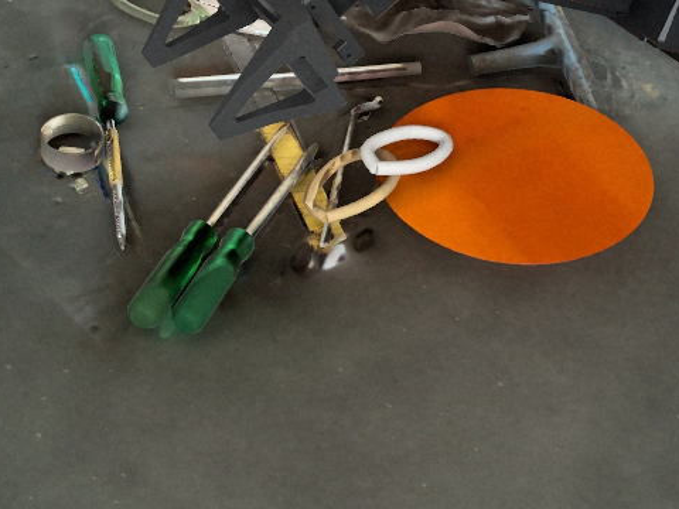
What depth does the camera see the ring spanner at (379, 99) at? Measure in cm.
154 centimetres
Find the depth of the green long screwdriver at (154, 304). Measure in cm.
134 centimetres
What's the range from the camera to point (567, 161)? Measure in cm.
147 centimetres
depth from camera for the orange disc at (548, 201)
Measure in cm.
144 centimetres
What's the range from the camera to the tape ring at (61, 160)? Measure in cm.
146 centimetres
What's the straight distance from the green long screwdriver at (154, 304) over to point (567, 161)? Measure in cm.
33 centimetres
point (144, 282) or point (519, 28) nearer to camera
Point (144, 282)
